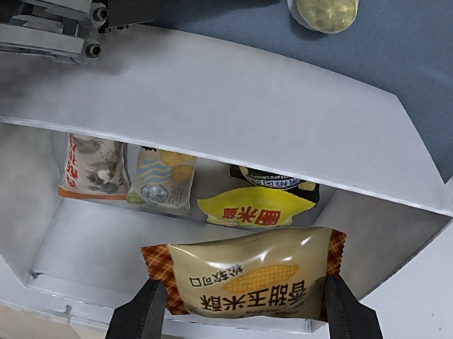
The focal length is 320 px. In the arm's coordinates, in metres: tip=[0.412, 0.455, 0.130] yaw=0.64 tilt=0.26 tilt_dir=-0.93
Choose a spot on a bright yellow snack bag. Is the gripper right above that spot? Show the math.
Bright yellow snack bag: pixel (273, 201)
Spot straight below the gripper: (250, 94)
Gap right in the picture ≈ 0.019 m
Gap up in the picture ≈ -0.079 m
Picture right, in the arm's axes = (cos(yaw), sin(yaw)) = (cos(0.64), sin(0.64)) = (0.802, 0.597)
Picture up, in the arm's axes = (-sin(yaw), cos(yaw)) = (-0.597, 0.802)
Move = gap right · picture right + gap up · picture up = 0.019 · (0.802, 0.597) + (-0.079) · (-0.597, 0.802) = (0.062, -0.052) m
Goal = tip + move = (0.412, 0.455) + (0.062, -0.052) = (0.474, 0.403) m
Length of the move = √(0.062² + (-0.052)²) = 0.081 m
Lined up (within 0.02 m)? 0.081 ≥ 0.02, so no
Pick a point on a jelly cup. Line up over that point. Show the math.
Jelly cup: pixel (335, 6)
Spot straight below the gripper: (250, 94)
Gap right in the picture ≈ 0.049 m
Gap up in the picture ≈ 0.079 m
Picture right, in the arm's axes = (cos(yaw), sin(yaw)) = (cos(0.64), sin(0.64)) = (0.802, 0.597)
Picture up, in the arm's axes = (-sin(yaw), cos(yaw)) = (-0.597, 0.802)
Move = gap right · picture right + gap up · picture up = 0.049 · (0.802, 0.597) + 0.079 · (-0.597, 0.802) = (-0.008, 0.093) m
Goal = tip + move = (0.412, 0.455) + (-0.008, 0.093) = (0.404, 0.548) m
Length of the move = √((-0.008)² + 0.093²) = 0.093 m
Lined up before moving (within 0.02 m)? 0.093 ≥ 0.02, so no
